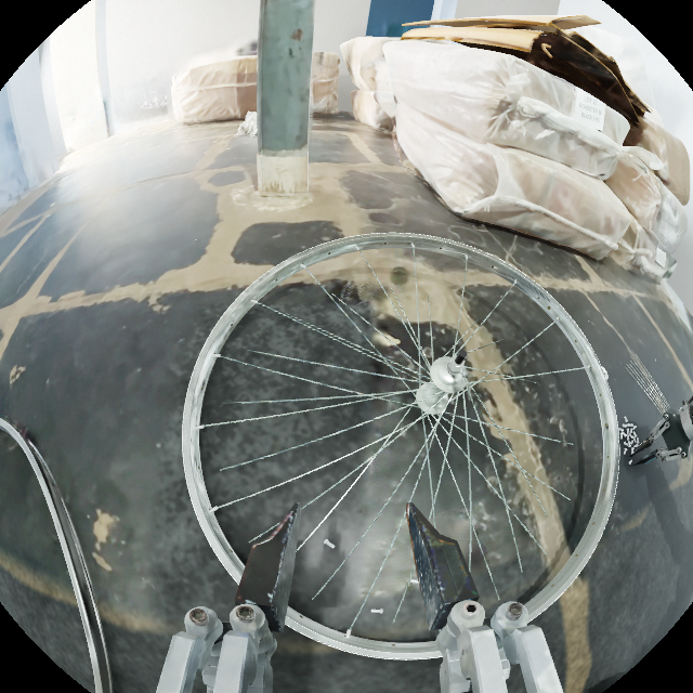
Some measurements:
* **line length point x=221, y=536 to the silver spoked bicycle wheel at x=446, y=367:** 29.4 centimeters
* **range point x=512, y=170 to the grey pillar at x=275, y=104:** 63.5 centimeters
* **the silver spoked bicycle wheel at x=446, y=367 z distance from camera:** 29.1 centimeters
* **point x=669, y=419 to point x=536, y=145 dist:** 75.6 centimeters
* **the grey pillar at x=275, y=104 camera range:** 53.4 centimeters
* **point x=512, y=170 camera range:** 61.5 centimeters
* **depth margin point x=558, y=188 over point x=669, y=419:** 36.3 centimeters
